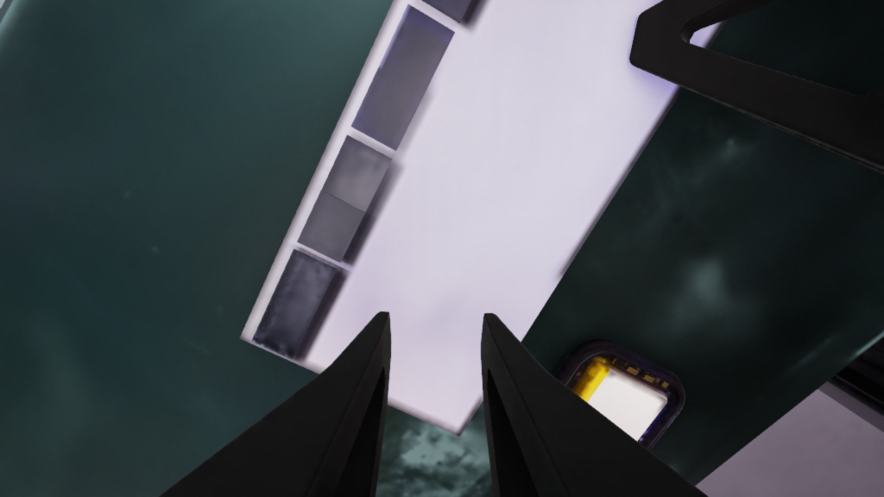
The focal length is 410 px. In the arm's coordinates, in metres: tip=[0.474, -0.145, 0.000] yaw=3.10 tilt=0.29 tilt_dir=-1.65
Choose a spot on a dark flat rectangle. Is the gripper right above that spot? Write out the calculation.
Dark flat rectangle: pixel (413, 60)
Where the gripper would land: (435, 286)
Error right in the image ≈ -0.007 m
Error up in the image ≈ 0.075 m
Image right, in the arm's axes = (cos(yaw), sin(yaw)) = (cos(3.10), sin(3.10)) = (-0.999, 0.042)
Image up, in the arm's axes = (-sin(yaw), cos(yaw)) = (-0.042, -0.999)
Move = error right × image right + error up × image up = -0.007 × (-0.999, 0.042) + 0.075 × (-0.042, -0.999) = (0.004, -0.075) m
New position = tip + move = (0.474, -0.145) + (0.004, -0.075) = (0.478, -0.220) m
Distance to move = √(0.004² + (-0.075)²) = 0.075 m
Lined up (within 0.02 m)? 0.075 ≥ 0.02, so no
